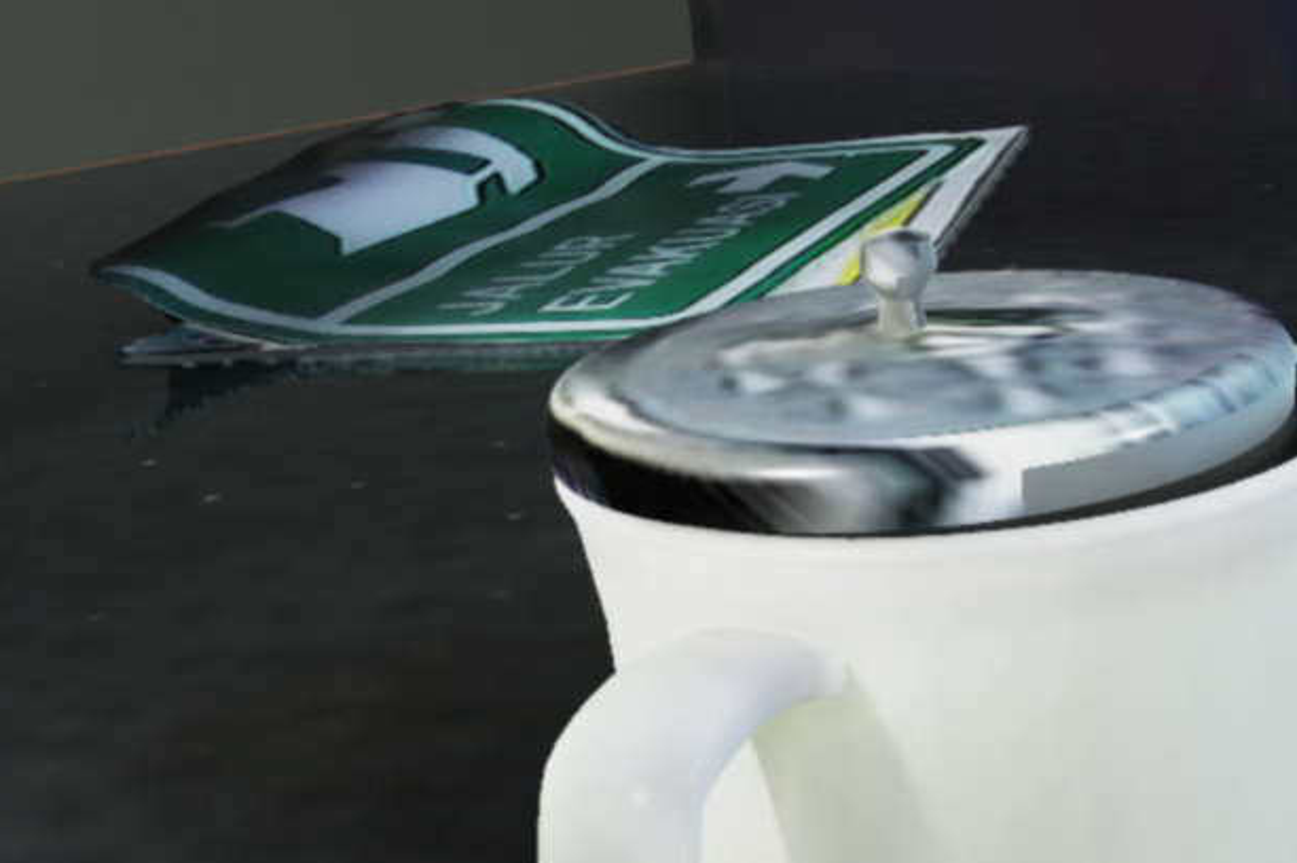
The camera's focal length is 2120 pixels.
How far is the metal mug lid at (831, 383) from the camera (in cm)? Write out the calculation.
Actual size ≈ 7.2 cm
Opposite edges: (546, 408), (1294, 345)
Size in the image = √((1294 − 546)² + (408 − 345)²) = 751 px
Depth = focal length × actual size ÷ size in the image = 2120 × 7.2 ÷ 751 = 20.3 cm
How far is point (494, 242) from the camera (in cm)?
68.5
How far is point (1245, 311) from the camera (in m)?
0.212
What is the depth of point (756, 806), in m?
0.201
